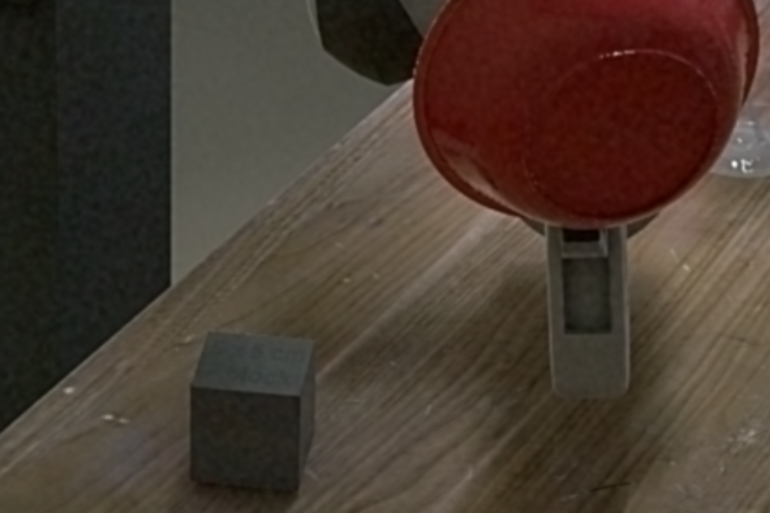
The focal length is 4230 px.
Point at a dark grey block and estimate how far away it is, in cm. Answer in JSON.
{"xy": [252, 424], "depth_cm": 202.4}
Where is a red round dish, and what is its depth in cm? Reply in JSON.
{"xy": [643, 100], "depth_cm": 186.8}
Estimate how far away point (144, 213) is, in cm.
269.2
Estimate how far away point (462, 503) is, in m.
2.03
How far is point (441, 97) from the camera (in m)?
1.89
